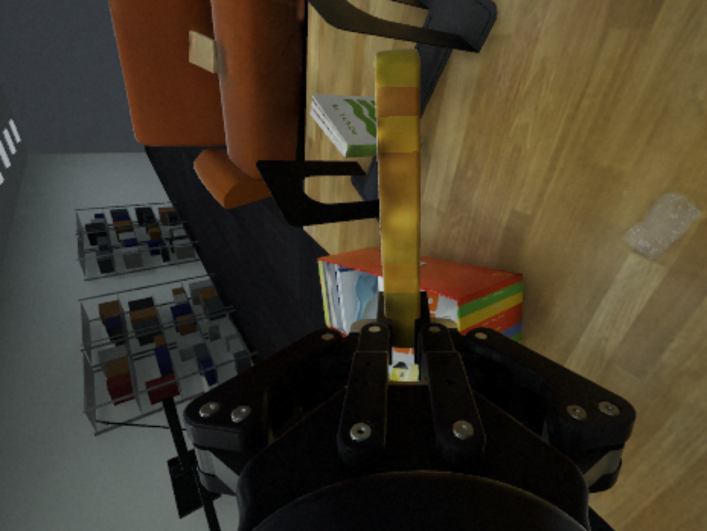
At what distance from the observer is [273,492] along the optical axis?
79 millimetres

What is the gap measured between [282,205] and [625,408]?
1.227 ft

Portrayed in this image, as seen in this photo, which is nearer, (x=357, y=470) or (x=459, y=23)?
(x=357, y=470)

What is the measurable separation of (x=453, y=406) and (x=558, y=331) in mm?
267

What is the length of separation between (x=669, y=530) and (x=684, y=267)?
0.723 ft

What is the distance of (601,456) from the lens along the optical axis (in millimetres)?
85

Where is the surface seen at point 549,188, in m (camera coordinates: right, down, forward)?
(0.172, -0.067, 0.280)

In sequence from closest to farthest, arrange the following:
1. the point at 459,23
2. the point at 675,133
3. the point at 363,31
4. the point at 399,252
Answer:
the point at 399,252 → the point at 675,133 → the point at 363,31 → the point at 459,23

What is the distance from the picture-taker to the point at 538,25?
26.4 centimetres

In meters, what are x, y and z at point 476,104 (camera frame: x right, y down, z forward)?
(0.124, -0.158, 0.328)

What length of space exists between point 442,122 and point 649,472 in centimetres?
37.6

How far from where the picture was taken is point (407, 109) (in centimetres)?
13.4

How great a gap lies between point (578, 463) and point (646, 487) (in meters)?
0.29

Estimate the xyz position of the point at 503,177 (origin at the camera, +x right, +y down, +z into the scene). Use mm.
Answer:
(147, -85, 317)

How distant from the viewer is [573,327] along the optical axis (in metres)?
0.28

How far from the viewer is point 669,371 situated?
22.7 centimetres

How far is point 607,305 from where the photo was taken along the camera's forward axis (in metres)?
0.26

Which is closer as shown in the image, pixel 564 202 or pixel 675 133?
pixel 675 133

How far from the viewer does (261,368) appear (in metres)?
0.12

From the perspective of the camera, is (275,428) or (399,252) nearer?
(275,428)

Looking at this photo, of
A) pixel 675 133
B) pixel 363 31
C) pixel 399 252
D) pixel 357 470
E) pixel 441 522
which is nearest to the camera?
pixel 441 522

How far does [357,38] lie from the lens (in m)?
0.47
